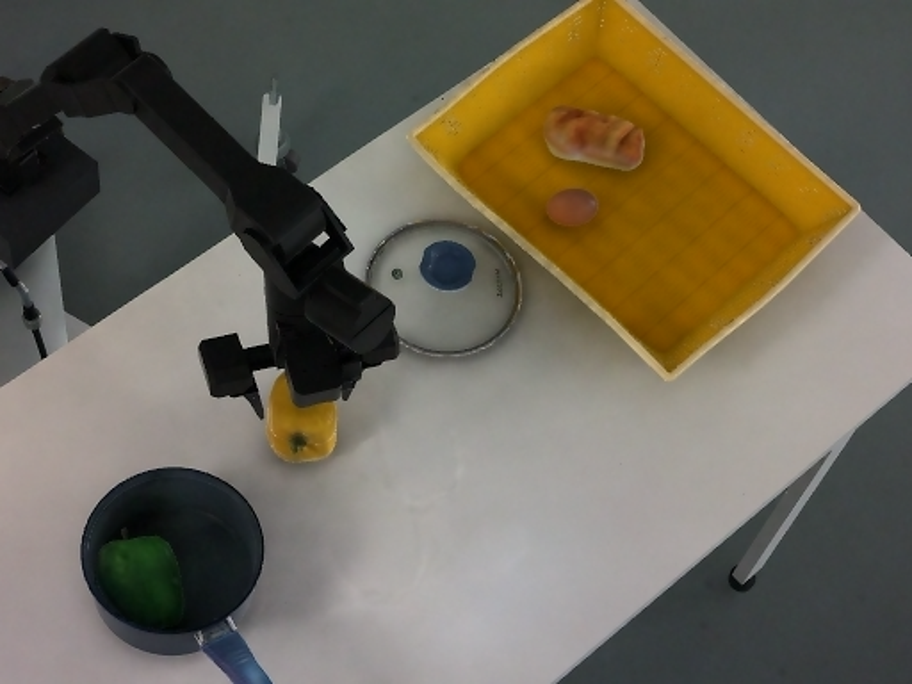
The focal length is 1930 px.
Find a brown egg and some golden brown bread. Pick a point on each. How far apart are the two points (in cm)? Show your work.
Brown egg: pixel (578, 211), depth: about 212.2 cm
Golden brown bread: pixel (569, 130), depth: about 216.3 cm
Difference across the image: about 9.3 cm
Depth difference = 216.3 - 212.2 = 4.1 cm
Distance = sqrt(difference across the image^2 + depth difference^2) = sqrt(9.3^2 + 4.1^2) = 10.2 cm
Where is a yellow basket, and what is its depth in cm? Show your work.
Location: (647, 252)
Opposite edges: (500, 55), (771, 300)
Span in pixels = sqrt((771 - 500)^2 + (300 - 55)^2) = 365 px
True span: about 41.6 cm
Depth = focal length * true span / span in pixels = 1930 * 41.6 / 365 = 220.0 cm
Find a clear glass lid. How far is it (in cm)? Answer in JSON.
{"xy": [481, 291], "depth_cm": 208.9}
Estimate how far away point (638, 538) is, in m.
1.997
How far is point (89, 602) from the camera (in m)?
1.898
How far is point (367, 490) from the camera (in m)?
1.989
